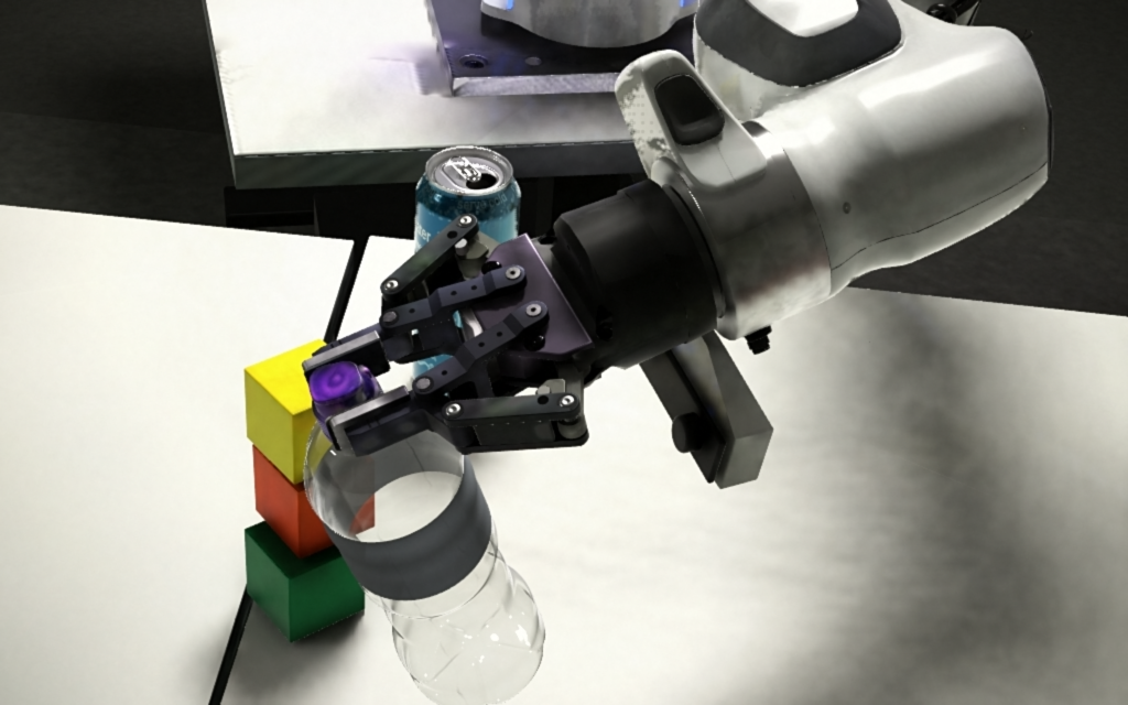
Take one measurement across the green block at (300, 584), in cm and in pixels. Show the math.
True span ≈ 7.0 cm
Endpoints: (263, 521), (326, 626)
Apparent span = √((326 − 263)² + (626 − 521)²) = 122 px
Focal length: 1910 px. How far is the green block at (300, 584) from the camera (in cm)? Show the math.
Distance from the camera = focal length × true span / apparent span = 1910 × 7.0 / 122 = 109.6 cm
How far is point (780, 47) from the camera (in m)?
0.86
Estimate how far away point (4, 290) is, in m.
1.33
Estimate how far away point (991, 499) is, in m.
1.22
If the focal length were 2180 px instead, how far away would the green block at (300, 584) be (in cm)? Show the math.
Distance from the camera = focal length × true span / apparent span = 2180 × 7.0 / 122 = 125.1 cm
